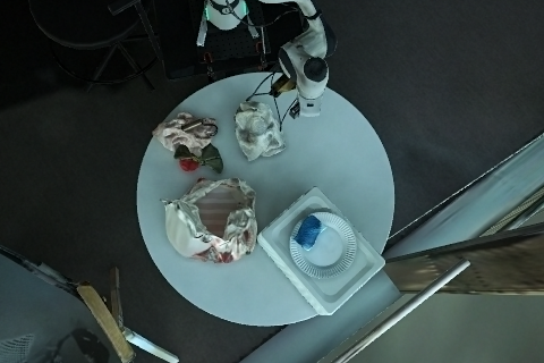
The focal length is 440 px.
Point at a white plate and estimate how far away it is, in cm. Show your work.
Location: (329, 244)
Endpoints: (299, 221), (346, 269)
Size in pixels = sqrt((346 - 299)^2 + (269 - 221)^2) = 67 px
Real size ≈ 22.2 cm
Depth = focal length * real size / size in pixels = 440 * 22.2 / 67 = 145.8 cm
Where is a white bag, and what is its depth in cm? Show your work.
Location: (219, 222)
Endpoints: (165, 223), (254, 217)
Size in pixels = sqrt((254 - 165)^2 + (223 - 217)^2) = 89 px
Real size ≈ 32.4 cm
Depth = focal length * real size / size in pixels = 440 * 32.4 / 89 = 160.2 cm
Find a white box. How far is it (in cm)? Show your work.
Location: (323, 303)
Endpoints: (283, 212), (355, 291)
Size in pixels = sqrt((355 - 283)^2 + (291 - 212)^2) = 107 px
Real size ≈ 35.6 cm
Depth = focal length * real size / size in pixels = 440 * 35.6 / 107 = 146.4 cm
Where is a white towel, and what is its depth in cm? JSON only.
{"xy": [263, 141], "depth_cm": 166.2}
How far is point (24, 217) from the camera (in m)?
2.45
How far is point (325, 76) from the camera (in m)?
1.25
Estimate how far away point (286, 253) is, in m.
1.48
